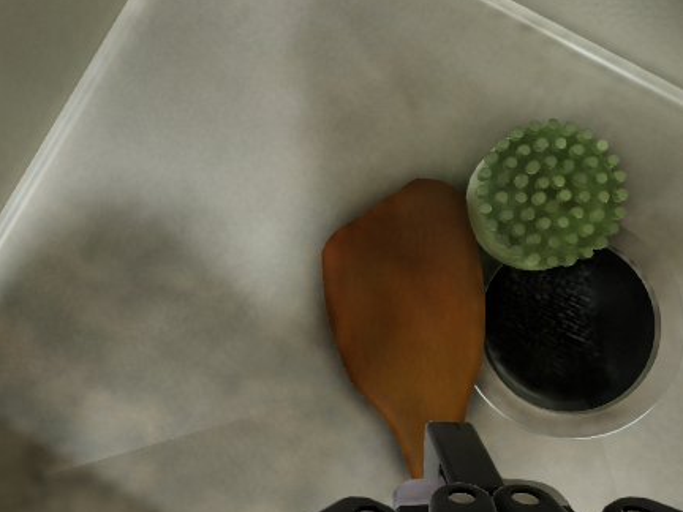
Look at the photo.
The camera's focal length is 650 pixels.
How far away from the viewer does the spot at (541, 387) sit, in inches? Around 12.9 inches
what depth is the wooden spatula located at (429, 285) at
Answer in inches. Around 12.1 inches
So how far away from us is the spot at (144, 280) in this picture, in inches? Around 12.2 inches
